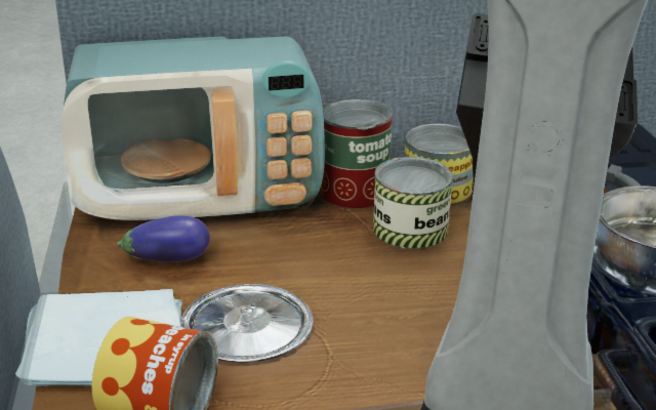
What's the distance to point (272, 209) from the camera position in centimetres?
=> 84.1
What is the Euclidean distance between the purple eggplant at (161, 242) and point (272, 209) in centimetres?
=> 12.4
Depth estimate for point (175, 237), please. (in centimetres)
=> 75.5
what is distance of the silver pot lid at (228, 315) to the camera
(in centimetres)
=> 70.6
